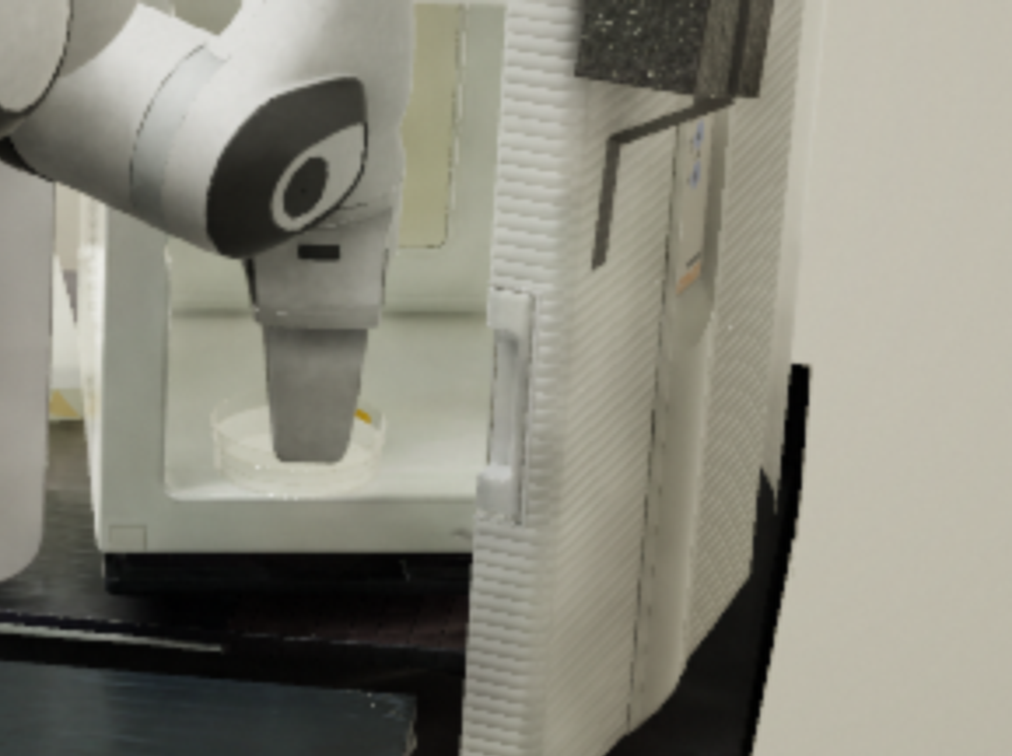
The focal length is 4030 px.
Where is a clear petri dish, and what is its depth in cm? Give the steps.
Pixel: (334, 488)
Endpoints: (217, 473), (378, 477)
Apparent size = √((378 - 217)² + (477 - 473)²) = 161 px
True size ≈ 8.7 cm
Depth = focal length · true size / apparent size = 4030 · 8.7 / 161 = 217.8 cm
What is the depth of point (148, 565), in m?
2.197
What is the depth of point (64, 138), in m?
1.918
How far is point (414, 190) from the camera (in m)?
2.382
